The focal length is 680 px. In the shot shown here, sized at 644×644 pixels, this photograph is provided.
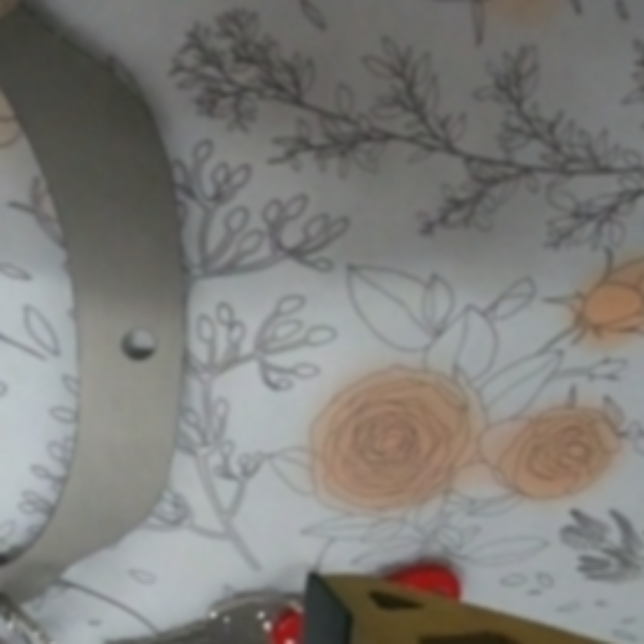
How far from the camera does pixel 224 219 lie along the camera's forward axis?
126 millimetres

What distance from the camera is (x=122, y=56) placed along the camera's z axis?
4.36 inches

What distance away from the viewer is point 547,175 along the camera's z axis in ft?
0.458

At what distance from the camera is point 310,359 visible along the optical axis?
143 millimetres

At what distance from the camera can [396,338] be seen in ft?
0.480

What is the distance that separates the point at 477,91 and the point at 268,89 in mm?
37

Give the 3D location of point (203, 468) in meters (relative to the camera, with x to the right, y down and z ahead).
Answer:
(-0.028, 0.033, 0.148)

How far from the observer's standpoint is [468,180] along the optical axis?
136 millimetres

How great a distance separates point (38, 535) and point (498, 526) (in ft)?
0.367

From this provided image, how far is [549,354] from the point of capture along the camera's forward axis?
15.8cm

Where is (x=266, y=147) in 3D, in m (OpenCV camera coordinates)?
(-0.012, -0.031, 0.123)

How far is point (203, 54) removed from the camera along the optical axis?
4.49 inches

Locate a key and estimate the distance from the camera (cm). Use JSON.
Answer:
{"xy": [242, 633], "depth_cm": 16.9}
